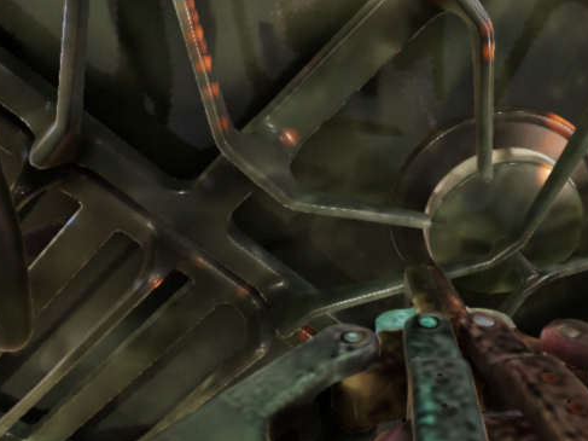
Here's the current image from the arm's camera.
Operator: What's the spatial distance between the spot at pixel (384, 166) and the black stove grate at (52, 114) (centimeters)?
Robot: Roughly 15 centimeters
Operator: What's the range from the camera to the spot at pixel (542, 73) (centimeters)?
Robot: Roughly 24 centimeters
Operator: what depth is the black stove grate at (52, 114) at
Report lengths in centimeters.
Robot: Roughly 24 centimeters
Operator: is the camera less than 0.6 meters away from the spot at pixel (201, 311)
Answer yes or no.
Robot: Yes
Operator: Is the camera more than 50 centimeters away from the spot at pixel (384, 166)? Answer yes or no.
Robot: No
